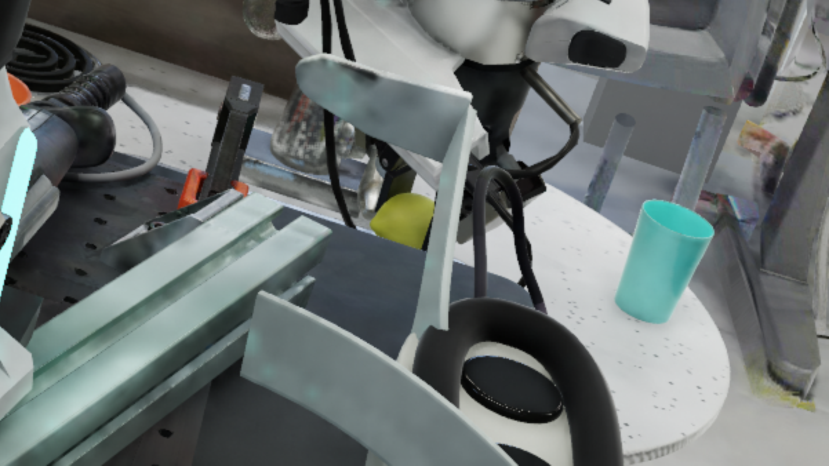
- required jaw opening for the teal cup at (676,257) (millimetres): 42
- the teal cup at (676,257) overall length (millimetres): 79
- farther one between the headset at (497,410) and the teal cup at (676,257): teal cup
